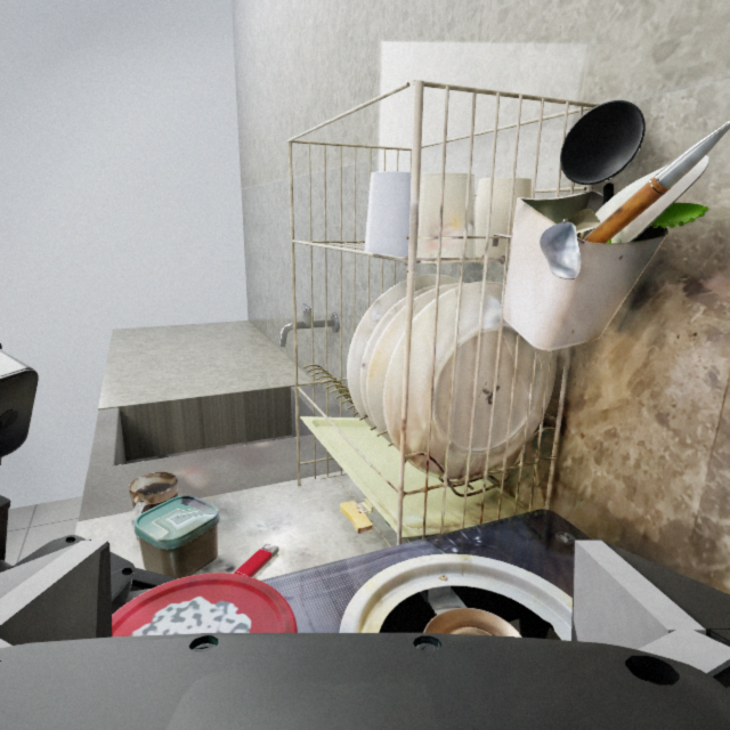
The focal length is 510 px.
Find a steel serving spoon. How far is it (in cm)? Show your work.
Location: (557, 245)
Opposite edges: (542, 253), (578, 247)
Apparent size = sqrt((578 - 542)^2 + (253 - 247)^2) = 36 px
Real size: about 2.7 cm
Distance from the camera = focal length * real size / apparent size = 510 * 2.7 / 36 = 38.2 cm
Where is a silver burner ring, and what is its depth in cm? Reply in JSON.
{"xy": [461, 566], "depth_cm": 48.9}
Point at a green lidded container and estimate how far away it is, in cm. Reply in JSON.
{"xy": [197, 559], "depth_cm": 72.1}
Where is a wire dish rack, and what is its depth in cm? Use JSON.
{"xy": [356, 513], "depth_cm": 62.8}
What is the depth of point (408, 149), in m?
0.877
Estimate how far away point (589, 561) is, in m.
0.110
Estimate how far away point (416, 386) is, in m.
0.537
